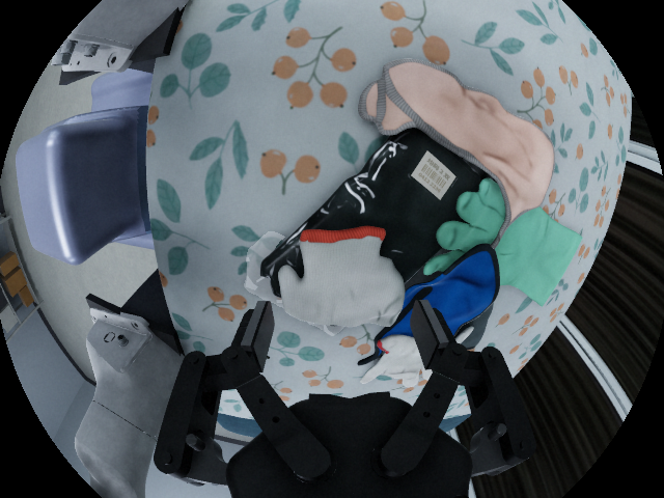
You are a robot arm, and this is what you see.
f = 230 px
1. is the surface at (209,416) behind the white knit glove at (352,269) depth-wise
Nope
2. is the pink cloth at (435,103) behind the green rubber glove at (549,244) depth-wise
Nope
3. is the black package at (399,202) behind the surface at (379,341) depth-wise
Nope
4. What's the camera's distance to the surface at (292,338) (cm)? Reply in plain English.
The estimated depth of the surface at (292,338) from the camera is 26.7 cm.
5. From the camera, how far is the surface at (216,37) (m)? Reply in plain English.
Looking through the camera, the surface at (216,37) is about 0.120 m away.
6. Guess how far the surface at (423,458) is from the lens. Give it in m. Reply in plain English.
In camera coordinates, the surface at (423,458) has a depth of 0.050 m.
